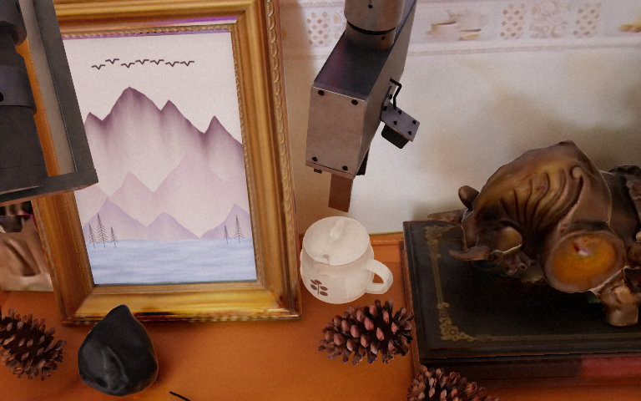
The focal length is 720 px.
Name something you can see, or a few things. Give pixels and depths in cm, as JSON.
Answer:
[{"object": "white cup", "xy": [333, 286], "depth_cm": 81.3}, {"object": "brown pine cone", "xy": [22, 345], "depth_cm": 76.6}, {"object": "black speaker", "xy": [108, 354], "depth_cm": 74.7}]

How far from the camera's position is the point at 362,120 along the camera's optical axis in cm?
54.4

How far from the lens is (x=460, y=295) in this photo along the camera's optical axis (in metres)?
0.771

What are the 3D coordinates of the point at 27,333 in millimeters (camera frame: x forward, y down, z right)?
(771, 144, -316)

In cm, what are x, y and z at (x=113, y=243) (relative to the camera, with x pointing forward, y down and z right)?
(80.9, 4.9, -23.5)

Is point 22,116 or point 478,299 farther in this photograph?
point 478,299

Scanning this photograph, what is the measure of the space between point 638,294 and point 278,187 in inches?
15.03

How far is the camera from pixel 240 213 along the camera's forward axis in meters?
0.788

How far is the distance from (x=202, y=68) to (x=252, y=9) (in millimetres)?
84

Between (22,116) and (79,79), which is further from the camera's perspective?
(79,79)

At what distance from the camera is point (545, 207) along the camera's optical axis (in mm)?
676

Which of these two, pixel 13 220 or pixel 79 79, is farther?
pixel 13 220

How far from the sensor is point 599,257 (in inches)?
26.78

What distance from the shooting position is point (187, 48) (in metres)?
0.708

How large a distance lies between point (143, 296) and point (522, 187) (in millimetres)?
441

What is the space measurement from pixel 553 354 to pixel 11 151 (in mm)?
582

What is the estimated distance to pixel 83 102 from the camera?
735 millimetres

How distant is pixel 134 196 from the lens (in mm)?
782
